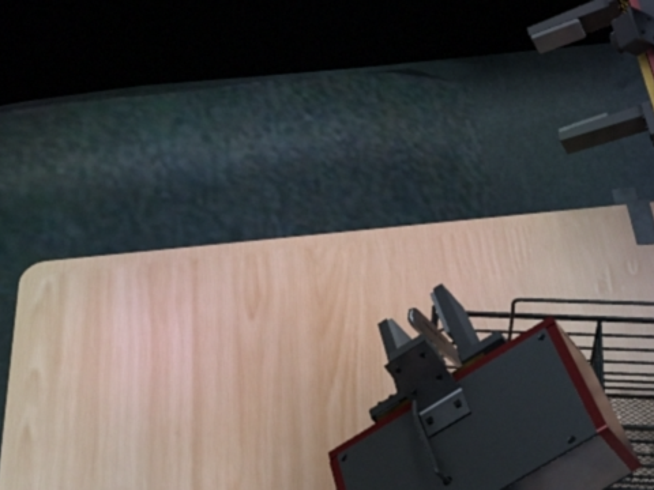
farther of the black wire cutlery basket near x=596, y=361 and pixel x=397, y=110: pixel x=397, y=110
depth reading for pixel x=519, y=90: 2.03 metres
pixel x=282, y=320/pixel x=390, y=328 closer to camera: pixel x=390, y=328
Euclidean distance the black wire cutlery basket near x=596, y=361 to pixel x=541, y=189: 1.08 metres
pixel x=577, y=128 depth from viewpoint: 0.90 metres
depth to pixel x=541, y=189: 1.89 metres
